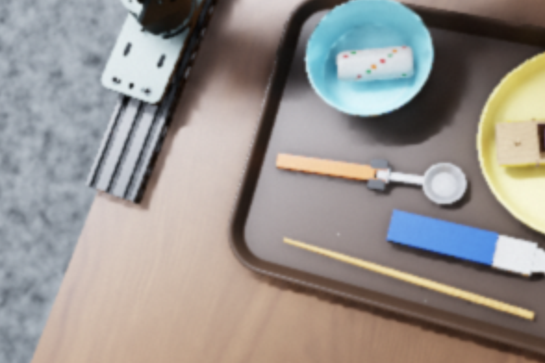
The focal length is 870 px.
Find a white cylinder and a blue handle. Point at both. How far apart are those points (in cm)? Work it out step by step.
White cylinder: at (392, 63), depth ~ 83.8 cm
Blue handle: at (460, 239), depth ~ 80.7 cm
Difference across the image ~ 17.7 cm
Depth difference = 83.8 - 80.7 = 3.1 cm
Straight-line distance = sqrt(difference across the image**2 + depth difference**2) = sqrt(17.7**2 + 3.1**2) = 18.0 cm
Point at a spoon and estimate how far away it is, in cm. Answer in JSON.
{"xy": [442, 176], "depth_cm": 83.4}
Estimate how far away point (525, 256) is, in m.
0.792
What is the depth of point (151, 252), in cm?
90.6
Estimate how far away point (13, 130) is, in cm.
182.9
